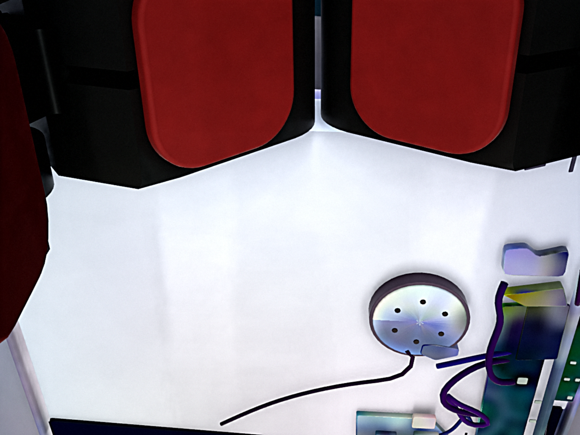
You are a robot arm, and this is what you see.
The additional distance from the camera to the spot at (379, 393), beyond the spot at (424, 49), is 3.3 inches.
Looking at the spot at (311, 94) and the spot at (360, 384), the camera sits closer to the spot at (311, 94).
Measured from the camera, the closer of the spot at (401, 258) and the spot at (71, 357) is the spot at (401, 258).
As the crow flies, the spot at (360, 384) to the spot at (379, 393) is 0.4 inches.
